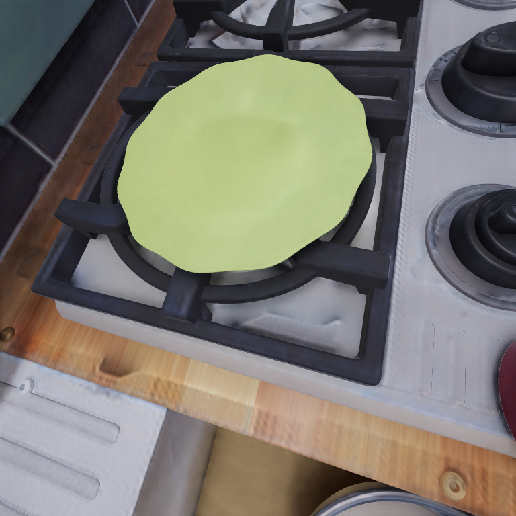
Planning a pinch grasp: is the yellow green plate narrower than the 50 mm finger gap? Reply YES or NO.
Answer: NO
